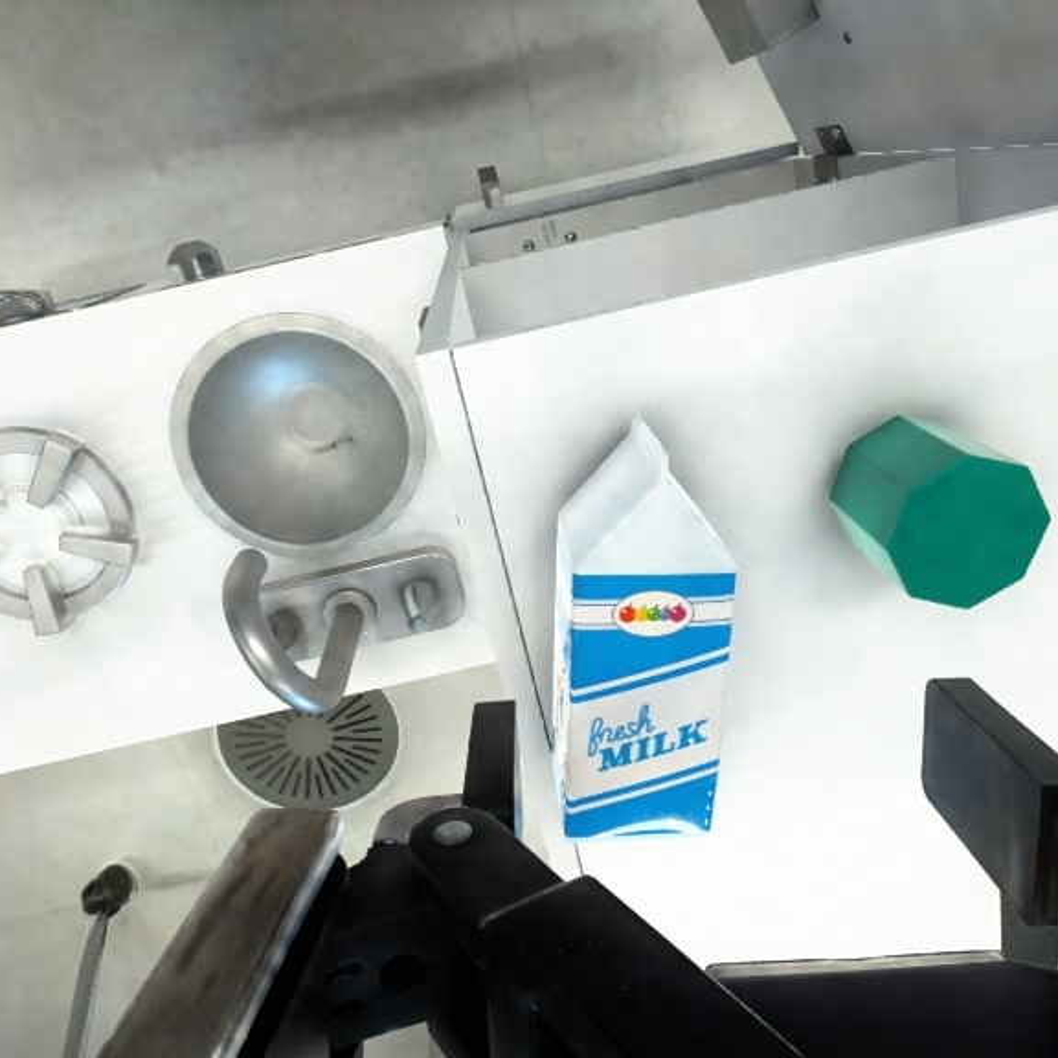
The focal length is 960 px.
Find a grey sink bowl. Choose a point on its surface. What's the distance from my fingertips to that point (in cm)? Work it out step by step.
Where the fingertips would meet: at (712, 715), depth ≈ 16.9 cm
Grey sink bowl: at (346, 423), depth ≈ 69.6 cm
Forward = object depth − fingertip depth = 69.6 − 16.9 = 52.7 cm
Right of the fingertips ≈ -17.3 cm
Down from the fingertips ≈ -10.9 cm
Straight-line distance = √(forward² + right² + down²) = √(52.7² + (-17.3)² + (-10.9)²) = 56.5 cm
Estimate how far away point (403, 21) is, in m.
0.94
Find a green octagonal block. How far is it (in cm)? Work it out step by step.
Location: (943, 518)
Opposite edges: (839, 466), (1030, 561)
Size in the image = √((1030 − 839)² + (561 − 466)²) = 213 px
Real size ≈ 5.2 cm
Distance from the camera = focal length × real size ÷ size in the image = 960 × 5.2 ÷ 213 = 23.4 cm
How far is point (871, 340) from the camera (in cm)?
24.9
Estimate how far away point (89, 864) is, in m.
1.26
